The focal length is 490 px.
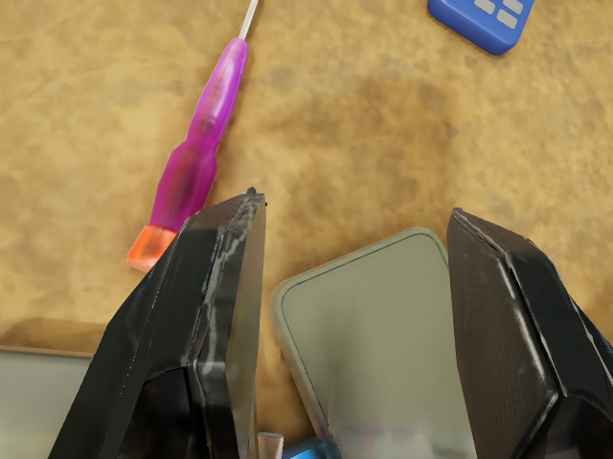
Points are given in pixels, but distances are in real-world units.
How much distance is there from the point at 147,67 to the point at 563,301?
0.189 meters

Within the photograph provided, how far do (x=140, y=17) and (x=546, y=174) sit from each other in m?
0.207

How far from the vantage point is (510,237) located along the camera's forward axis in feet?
0.276

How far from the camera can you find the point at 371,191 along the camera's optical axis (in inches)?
8.80

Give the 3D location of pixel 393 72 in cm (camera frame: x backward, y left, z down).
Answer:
(-23.9, -4.2, -7.6)

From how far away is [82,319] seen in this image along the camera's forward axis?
182 millimetres

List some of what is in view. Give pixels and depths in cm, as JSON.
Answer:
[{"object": "purple screwdriver", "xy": [184, 189], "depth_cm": 18.1}]

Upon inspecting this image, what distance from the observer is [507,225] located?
0.239 meters

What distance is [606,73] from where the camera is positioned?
27.6 centimetres

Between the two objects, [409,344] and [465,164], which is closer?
[409,344]

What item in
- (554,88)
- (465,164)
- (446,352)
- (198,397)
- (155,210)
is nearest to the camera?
(198,397)

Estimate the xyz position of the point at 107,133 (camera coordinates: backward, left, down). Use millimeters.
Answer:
(-197, 79, -38)

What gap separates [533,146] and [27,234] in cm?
23.4

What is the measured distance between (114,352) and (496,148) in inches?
8.84

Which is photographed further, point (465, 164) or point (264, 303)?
point (465, 164)

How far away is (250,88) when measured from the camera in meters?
0.217

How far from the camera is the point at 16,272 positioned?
0.589 ft

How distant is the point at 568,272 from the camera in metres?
0.244
